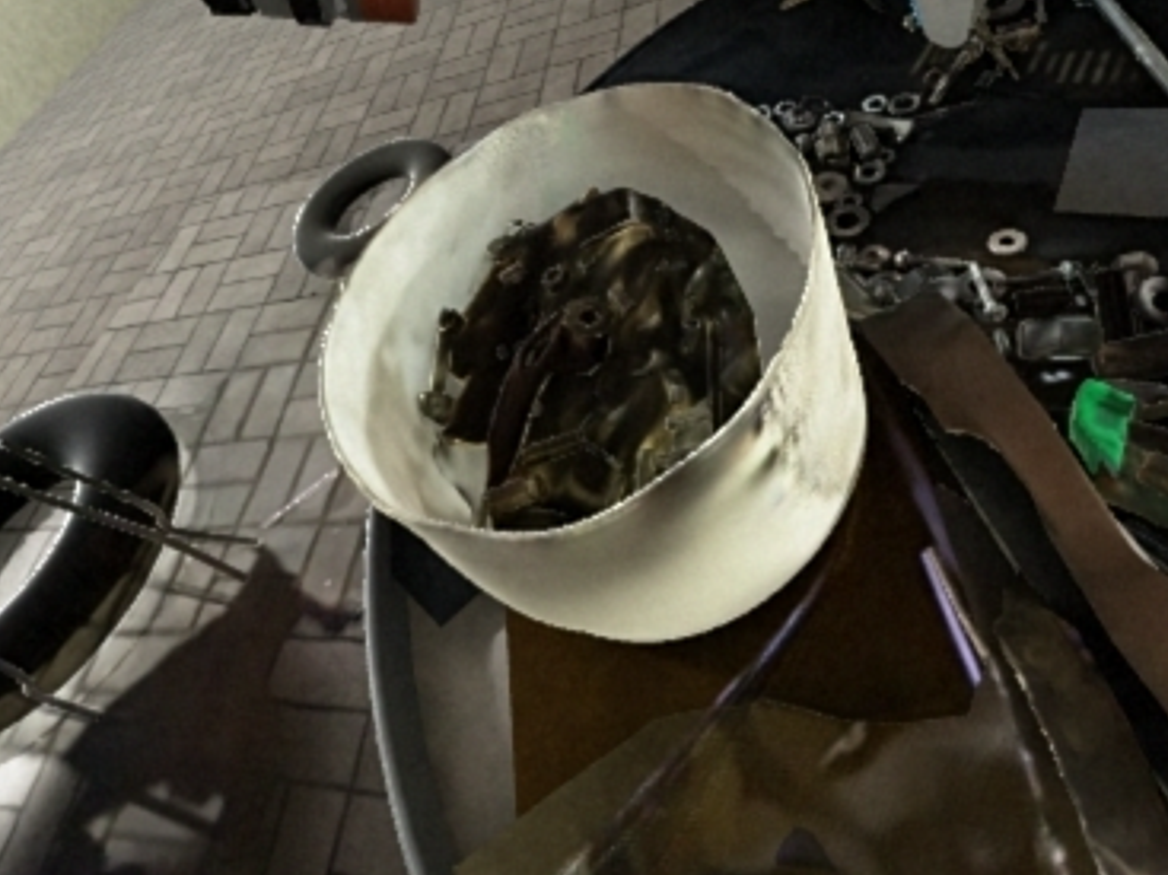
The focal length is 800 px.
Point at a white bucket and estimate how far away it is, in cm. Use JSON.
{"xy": [733, 526], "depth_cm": 18.8}
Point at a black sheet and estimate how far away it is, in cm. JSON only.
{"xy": [1023, 119], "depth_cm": 32.6}
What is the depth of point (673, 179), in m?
0.28
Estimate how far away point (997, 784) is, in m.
0.19
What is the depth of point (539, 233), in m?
0.28
